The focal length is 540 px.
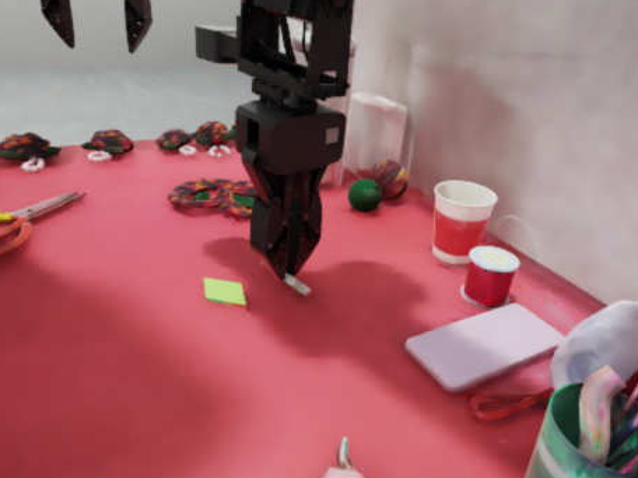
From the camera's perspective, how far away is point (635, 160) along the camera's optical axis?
1.585ft

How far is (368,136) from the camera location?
0.778 meters

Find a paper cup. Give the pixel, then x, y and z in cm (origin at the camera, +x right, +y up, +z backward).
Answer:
[466, 217], at (16.1, 2.4, -57.4)

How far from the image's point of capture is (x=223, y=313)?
0.503 m

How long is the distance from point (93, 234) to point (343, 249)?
0.278 metres

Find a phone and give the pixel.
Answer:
[518,340]

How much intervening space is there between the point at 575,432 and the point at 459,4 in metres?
0.519

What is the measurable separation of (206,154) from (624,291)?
624mm

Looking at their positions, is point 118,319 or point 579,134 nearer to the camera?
point 118,319

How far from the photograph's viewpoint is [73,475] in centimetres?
34.6

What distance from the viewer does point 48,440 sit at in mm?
368

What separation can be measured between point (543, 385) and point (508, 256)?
0.146 m

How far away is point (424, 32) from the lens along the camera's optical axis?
713mm

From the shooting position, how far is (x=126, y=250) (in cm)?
59.0

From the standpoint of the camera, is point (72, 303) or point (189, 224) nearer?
point (72, 303)

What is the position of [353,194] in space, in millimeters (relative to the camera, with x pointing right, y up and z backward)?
(46, 58, -704)

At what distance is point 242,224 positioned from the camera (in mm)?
664

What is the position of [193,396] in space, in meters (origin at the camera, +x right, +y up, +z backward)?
(-0.093, -0.119, -0.410)

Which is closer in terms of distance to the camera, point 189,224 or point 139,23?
point 189,224
